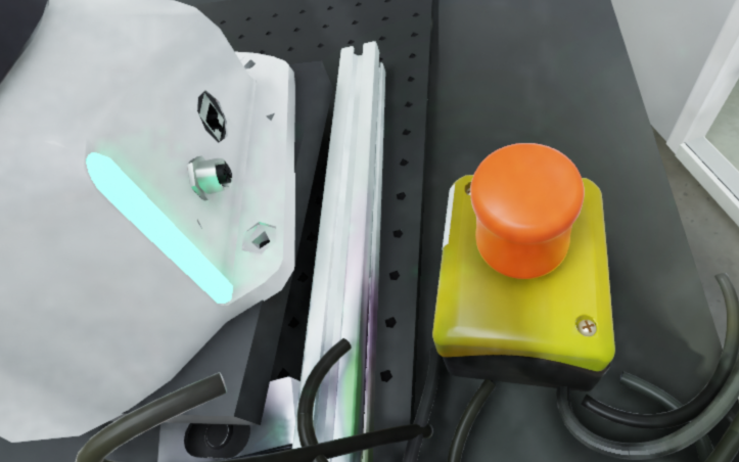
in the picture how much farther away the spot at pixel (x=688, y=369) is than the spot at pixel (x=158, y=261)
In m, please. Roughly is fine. 0.03m
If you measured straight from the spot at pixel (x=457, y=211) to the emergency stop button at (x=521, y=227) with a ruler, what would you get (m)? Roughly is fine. 0.06m
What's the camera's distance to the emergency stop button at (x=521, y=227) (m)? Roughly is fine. 0.13m
